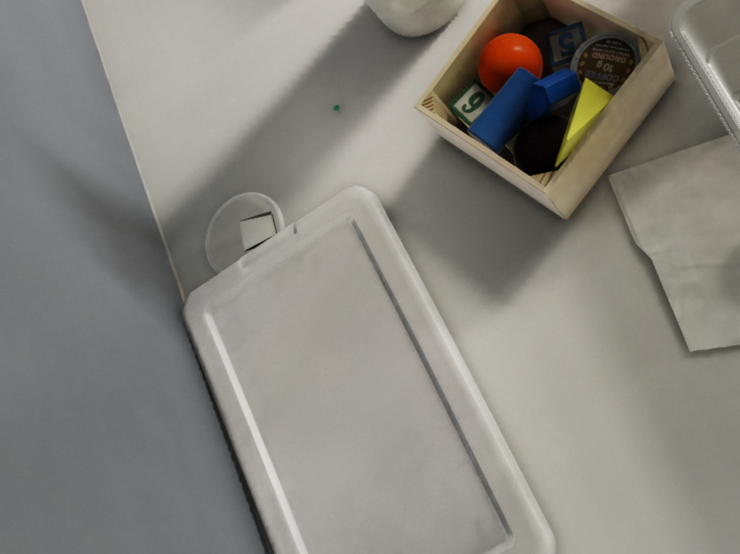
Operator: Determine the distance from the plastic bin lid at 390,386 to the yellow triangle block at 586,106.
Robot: Between the plastic bin lid at 390,386 and the yellow triangle block at 586,106, the distance is 25.5 cm.
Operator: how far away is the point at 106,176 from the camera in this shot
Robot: Seen from the camera, the point at 106,176 lies at a depth of 84.7 cm.
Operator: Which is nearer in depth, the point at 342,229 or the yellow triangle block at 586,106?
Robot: Comparing how far the point at 342,229 and the yellow triangle block at 586,106 are from the camera, the nearer is the yellow triangle block at 586,106.
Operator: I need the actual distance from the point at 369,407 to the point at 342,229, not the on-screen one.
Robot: The segment joining the point at 369,407 and the point at 342,229 has a length of 15.0 cm.
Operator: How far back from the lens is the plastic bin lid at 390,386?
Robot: The depth of the plastic bin lid at 390,386 is 74.2 cm.
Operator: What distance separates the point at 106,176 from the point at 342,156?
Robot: The vector from the point at 106,176 to the point at 342,156 has a length of 21.5 cm.
